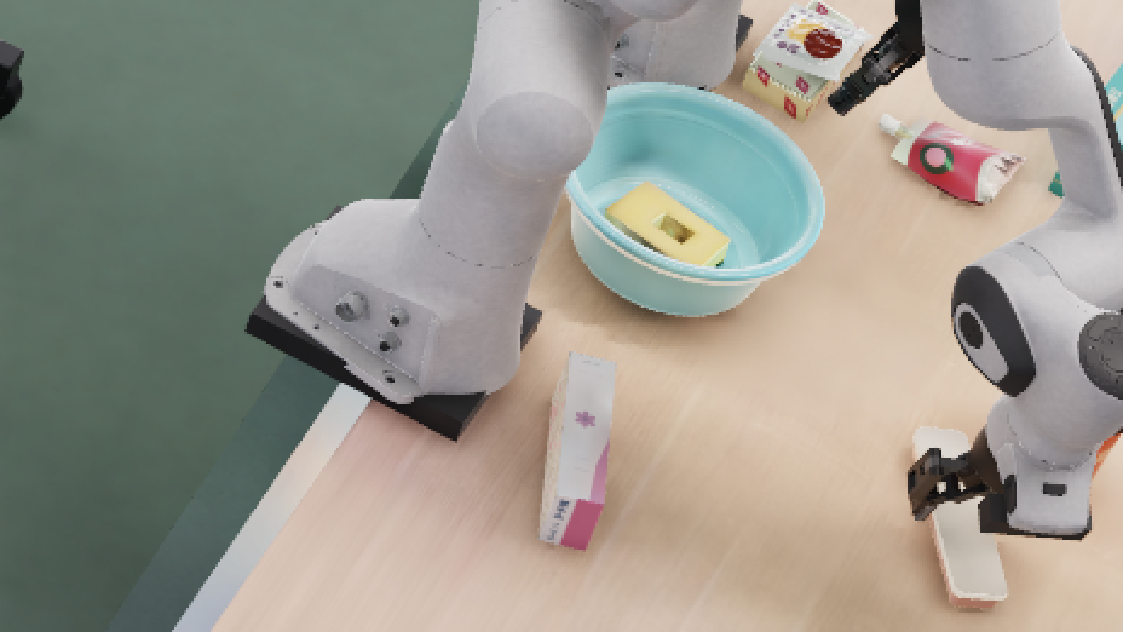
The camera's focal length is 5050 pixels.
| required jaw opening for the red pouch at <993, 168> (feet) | 0.3 |
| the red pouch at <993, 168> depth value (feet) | 15.4 |
